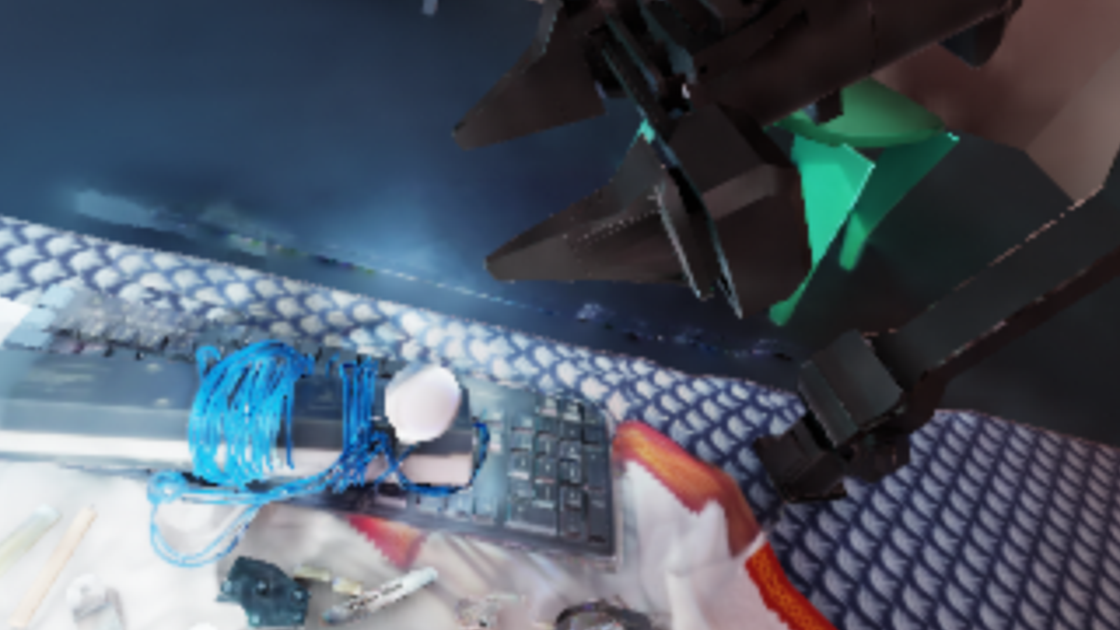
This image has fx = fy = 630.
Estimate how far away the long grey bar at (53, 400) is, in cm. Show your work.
Physical size ≈ 6.6 cm
Edges: (49, 465), (56, 354)
Size in pixels = √((56 − 49)² + (465 − 354)²) = 111 px
Depth = focal length × physical size / size in pixels = 630 × 6.6 / 111 = 37.5 cm
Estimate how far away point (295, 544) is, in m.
0.426
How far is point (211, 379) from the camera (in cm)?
38.2
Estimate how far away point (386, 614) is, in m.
0.412
